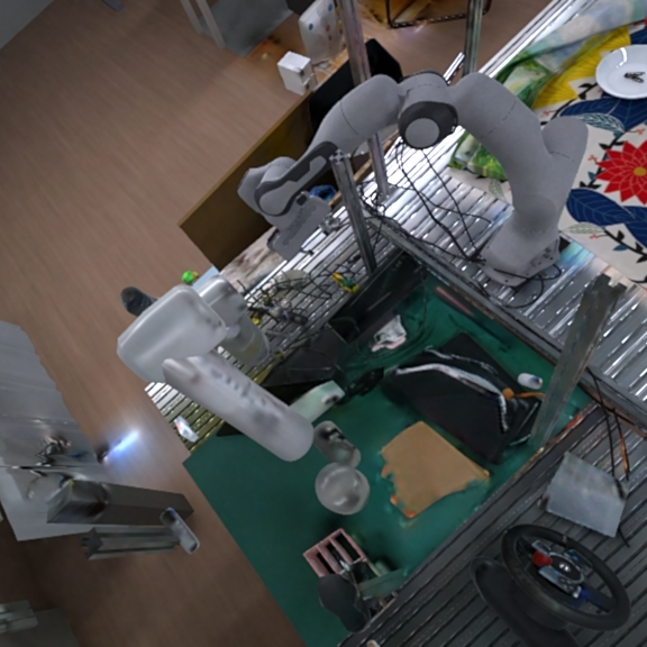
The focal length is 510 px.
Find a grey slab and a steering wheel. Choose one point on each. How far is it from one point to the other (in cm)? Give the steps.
Grey slab: at (594, 498), depth ≈ 121.2 cm
Steering wheel: at (527, 609), depth ≈ 107.5 cm
Gap across the image ≈ 29.9 cm
Depth gap = 121.2 - 107.5 = 13.7 cm
Distance = √(gap across the image² + depth gap²) = √(29.9² + 13.7²) = 32.9 cm
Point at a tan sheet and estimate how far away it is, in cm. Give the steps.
Pixel: (421, 479)
Opposite edges: (394, 504), (452, 445)
Size in pixels = √((452 - 394)² + (504 - 445)²) = 83 px
Real size ≈ 22.2 cm
Distance from the camera = focal length × real size / size in pixels = 510 × 22.2 / 83 = 136.4 cm
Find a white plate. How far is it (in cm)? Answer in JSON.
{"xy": [608, 69], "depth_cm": 156.5}
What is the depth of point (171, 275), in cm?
278.5
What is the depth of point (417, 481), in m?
1.36
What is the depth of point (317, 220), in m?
1.46
